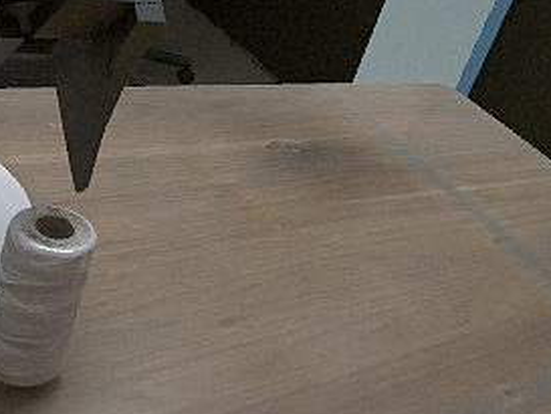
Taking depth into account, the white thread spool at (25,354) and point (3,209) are 16 cm apart.
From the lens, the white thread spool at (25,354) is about 54 cm away.
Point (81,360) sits 59 cm from the camera.
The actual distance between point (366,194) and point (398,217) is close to 4 cm.
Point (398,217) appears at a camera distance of 88 cm.
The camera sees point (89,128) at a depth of 57 cm.
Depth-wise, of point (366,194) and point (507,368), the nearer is point (507,368).
